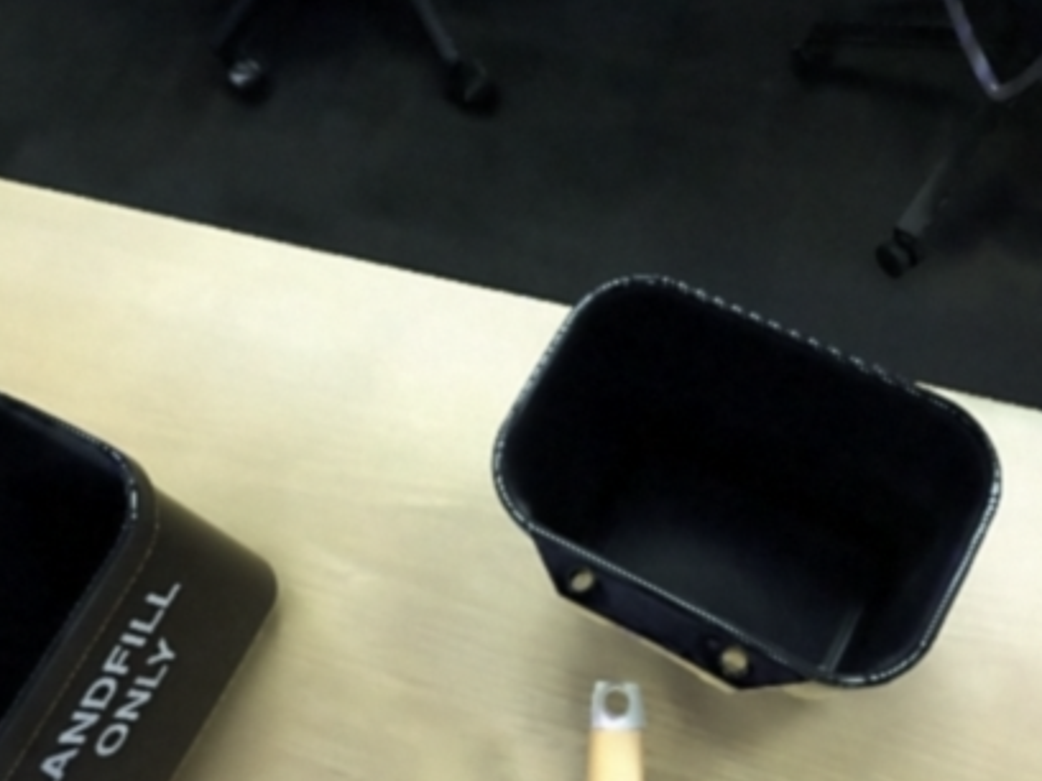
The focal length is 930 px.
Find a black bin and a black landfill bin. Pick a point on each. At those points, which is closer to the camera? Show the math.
Black bin: pixel (805, 468), depth: about 49.2 cm
Black landfill bin: pixel (67, 659), depth: about 37.8 cm
Depths: 37.8 < 49.2
Closer to the camera: black landfill bin
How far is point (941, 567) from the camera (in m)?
0.384
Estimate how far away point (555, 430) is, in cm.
43.0
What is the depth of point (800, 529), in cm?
52.9
